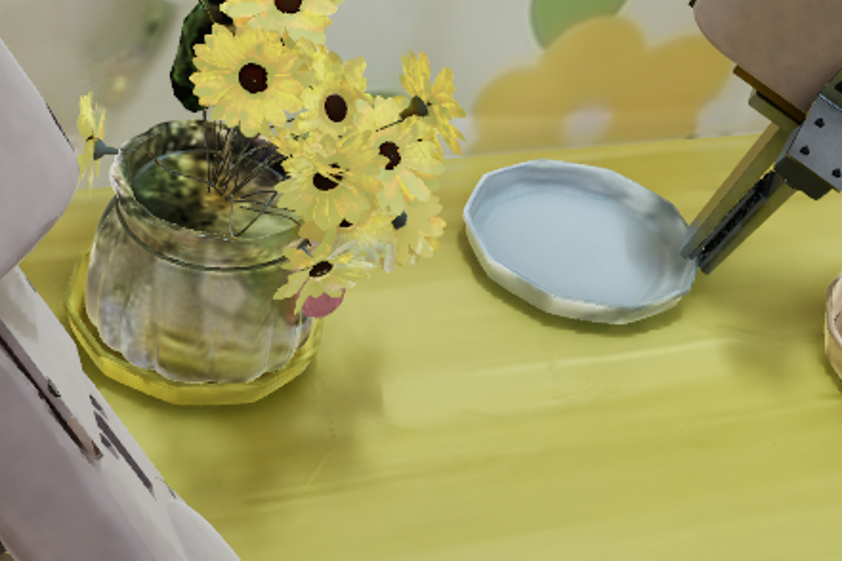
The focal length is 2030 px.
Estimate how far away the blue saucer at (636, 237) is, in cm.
94.6
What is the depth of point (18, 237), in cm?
29.6
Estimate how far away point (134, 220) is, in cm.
77.6
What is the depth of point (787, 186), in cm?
88.4
